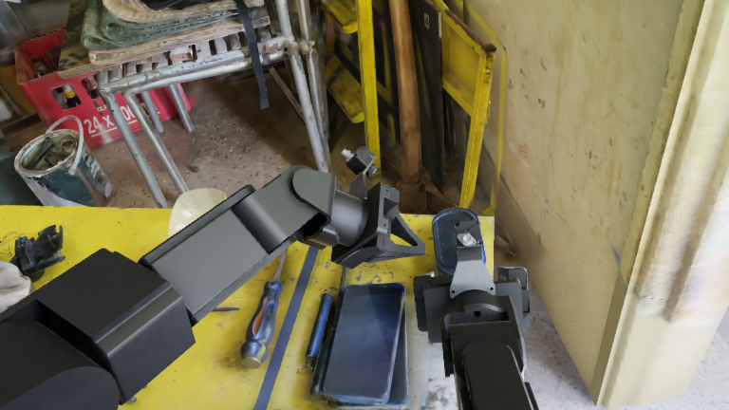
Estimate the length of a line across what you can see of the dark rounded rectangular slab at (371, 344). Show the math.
True size ≈ 7.3 cm
Edges: (333, 339), (396, 348)
Size in the image = √((396 - 333)² + (348 - 339)²) = 64 px
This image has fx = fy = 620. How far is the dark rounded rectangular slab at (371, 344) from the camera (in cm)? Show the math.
Depth = focal length · true size / size in the image = 620 · 7.3 / 64 = 70.7 cm
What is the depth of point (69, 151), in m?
1.635
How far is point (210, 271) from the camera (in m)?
0.568
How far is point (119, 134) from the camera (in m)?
1.888
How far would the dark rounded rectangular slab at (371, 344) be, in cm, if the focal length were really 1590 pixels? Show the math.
Depth = focal length · true size / size in the image = 1590 · 7.3 / 64 = 181.4 cm
